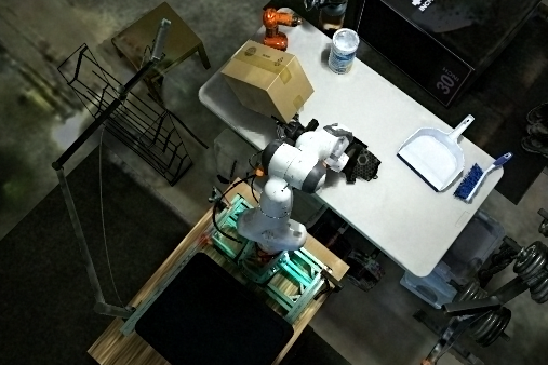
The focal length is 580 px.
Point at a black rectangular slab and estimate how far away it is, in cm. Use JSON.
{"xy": [238, 349], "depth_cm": 208.7}
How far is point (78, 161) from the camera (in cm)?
327.3
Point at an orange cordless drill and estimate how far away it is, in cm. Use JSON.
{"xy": [269, 19], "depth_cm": 235.7}
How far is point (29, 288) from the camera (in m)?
3.006
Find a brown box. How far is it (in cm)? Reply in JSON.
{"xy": [280, 78], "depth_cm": 219.5}
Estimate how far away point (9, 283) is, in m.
3.014
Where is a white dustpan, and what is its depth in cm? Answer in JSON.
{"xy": [426, 160], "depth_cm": 240.0}
